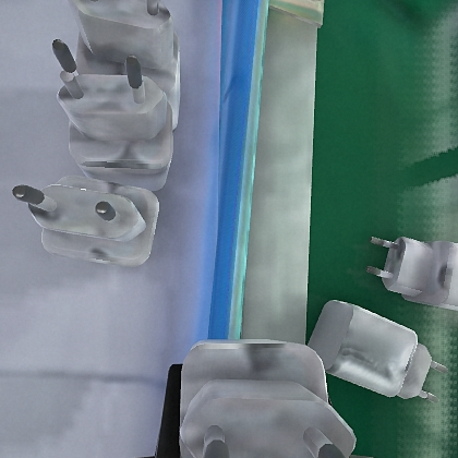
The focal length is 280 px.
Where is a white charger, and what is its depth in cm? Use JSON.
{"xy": [231, 382], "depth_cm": 7.0}
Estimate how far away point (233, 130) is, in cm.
15.0
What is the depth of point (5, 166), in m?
0.141
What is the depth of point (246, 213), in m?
0.138
